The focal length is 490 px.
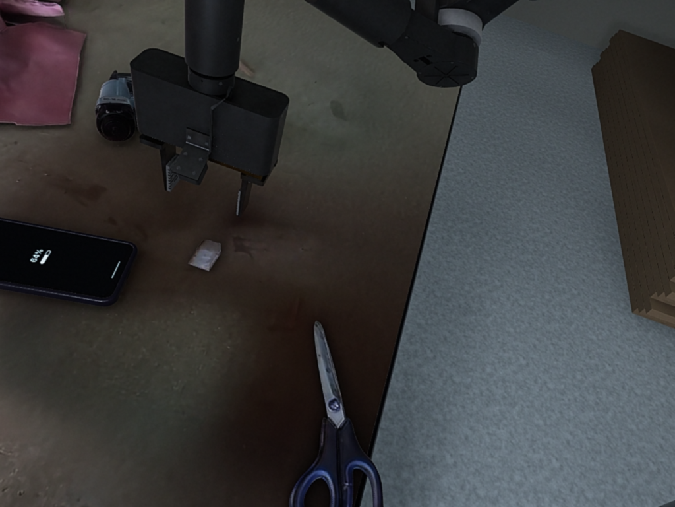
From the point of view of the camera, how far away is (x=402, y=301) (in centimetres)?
58.6

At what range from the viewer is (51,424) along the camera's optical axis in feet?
1.358

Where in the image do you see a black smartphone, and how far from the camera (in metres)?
[30,262], 0.498 metres

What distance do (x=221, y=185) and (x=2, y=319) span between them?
289 mm

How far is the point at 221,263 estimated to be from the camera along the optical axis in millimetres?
563

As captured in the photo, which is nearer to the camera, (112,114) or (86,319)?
(86,319)

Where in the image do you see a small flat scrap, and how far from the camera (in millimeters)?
[205,251], 561 millimeters

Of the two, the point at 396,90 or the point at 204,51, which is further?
the point at 396,90

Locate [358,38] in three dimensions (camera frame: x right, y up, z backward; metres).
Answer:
(0.043, 0.449, -1.025)

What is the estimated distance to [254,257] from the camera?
22.83 inches

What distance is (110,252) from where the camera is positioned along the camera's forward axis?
1.729 ft

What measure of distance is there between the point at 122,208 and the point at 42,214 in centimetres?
8.3

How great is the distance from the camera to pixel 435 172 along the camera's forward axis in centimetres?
77.2

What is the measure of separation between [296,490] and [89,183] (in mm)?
433

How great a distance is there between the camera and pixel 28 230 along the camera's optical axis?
522mm

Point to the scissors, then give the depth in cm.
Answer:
(332, 455), 43.8 cm

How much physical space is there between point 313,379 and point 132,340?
18.2 centimetres

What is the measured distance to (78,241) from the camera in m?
0.527

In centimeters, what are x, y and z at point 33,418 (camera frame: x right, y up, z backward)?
(-25.7, -13.9, -41.4)

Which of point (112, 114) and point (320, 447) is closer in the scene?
point (320, 447)
